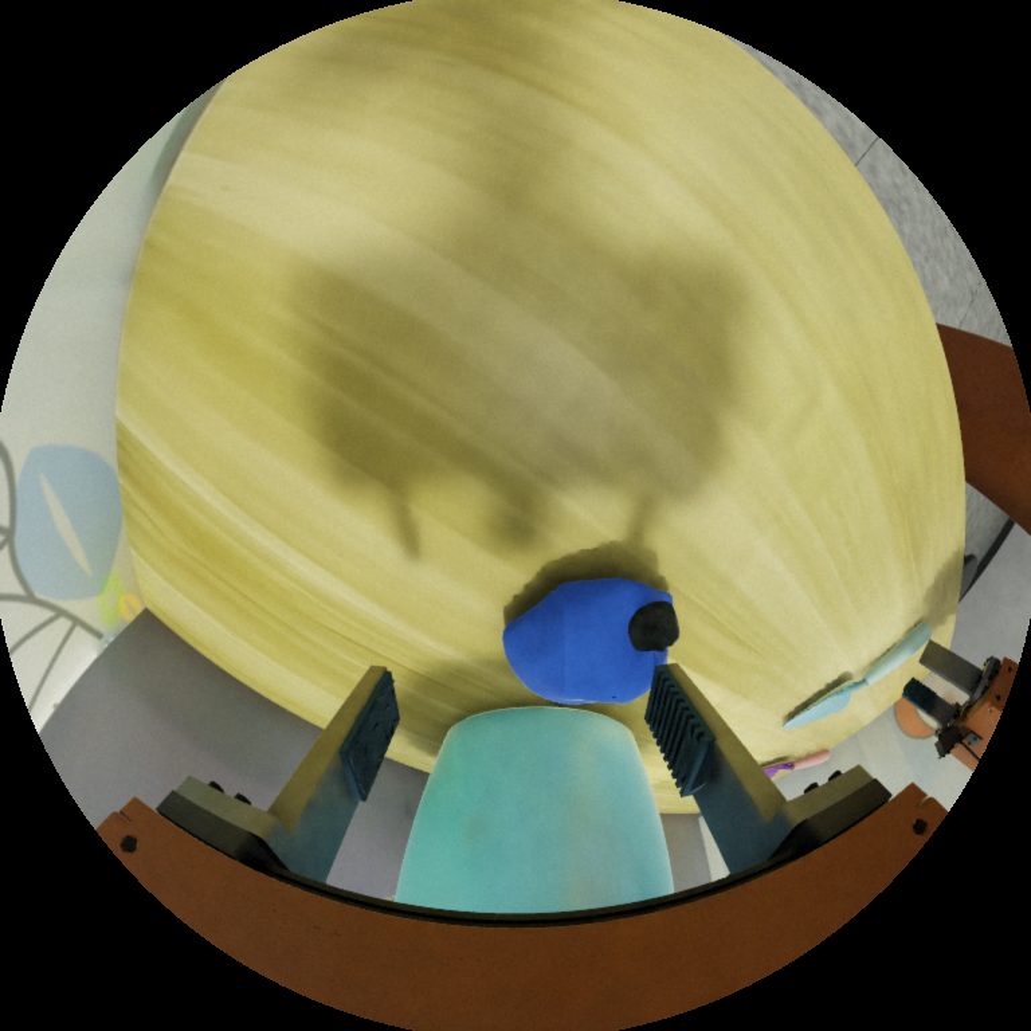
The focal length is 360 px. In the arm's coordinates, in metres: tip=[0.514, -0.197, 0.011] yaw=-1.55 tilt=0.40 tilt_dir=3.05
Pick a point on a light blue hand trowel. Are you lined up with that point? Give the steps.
Light blue hand trowel: at (886, 662)
Going straight down, the gripper lands at: (529, 576)
Gap right in the image ≈ 0.373 m
Gap up in the image ≈ -0.123 m
Image right, in the arm's axes = (cos(yaw), sin(yaw)) = (cos(-1.55), sin(-1.55)) = (0.021, -1.000)
Image up, in the arm's axes = (-sin(yaw), cos(yaw)) = (1.000, 0.021)
Move = gap right × image right + gap up × image up = 0.373 × (0.021, -1.000) + (-0.123) × (1.000, 0.021) = (-0.115, -0.376) m
Target = tip + move = (0.514, -0.197) + (-0.115, -0.376) = (0.399, -0.573) m
Distance to move = √((-0.115)² + (-0.376)²) = 0.393 m
Lined up (within 0.02 m)? 0.393 ≥ 0.02, so no
